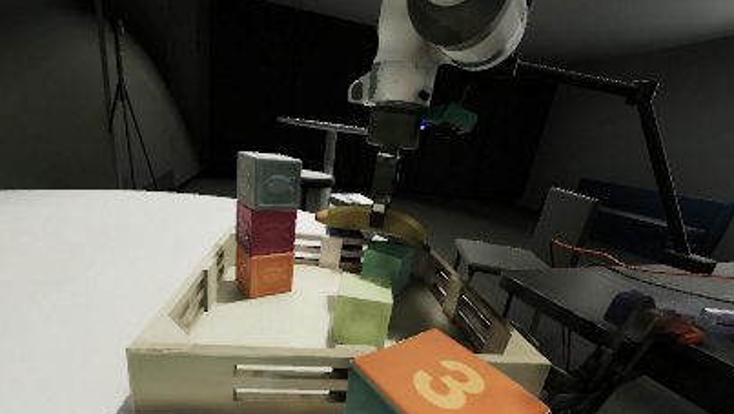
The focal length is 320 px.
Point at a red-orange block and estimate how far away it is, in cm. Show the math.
Pixel: (275, 272)
Edge pixels: (235, 271), (292, 275)
Apparent size = √((292 - 235)² + (275 - 271)²) = 57 px
Physical size ≈ 7.0 cm
Distance from the camera = focal length × physical size / apparent size = 320 × 7.0 / 57 = 39.3 cm
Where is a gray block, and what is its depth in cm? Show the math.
Pixel: (263, 174)
Edge pixels: (237, 181), (300, 181)
Apparent size = 300 - 237 = 63 px
Physical size ≈ 7.0 cm
Distance from the camera = focal length × physical size / apparent size = 320 × 7.0 / 63 = 35.6 cm
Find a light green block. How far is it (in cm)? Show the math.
Pixel: (357, 320)
Edge pixels: (335, 306), (389, 315)
Apparent size = √((389 - 335)² + (315 - 306)²) = 55 px
Physical size ≈ 5.1 cm
Distance from the camera = focal length × physical size / apparent size = 320 × 5.1 / 55 = 29.7 cm
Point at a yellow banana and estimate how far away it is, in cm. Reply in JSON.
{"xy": [414, 232], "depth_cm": 47.3}
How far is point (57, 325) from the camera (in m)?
0.29
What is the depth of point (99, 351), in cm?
26.8
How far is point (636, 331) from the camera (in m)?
0.33
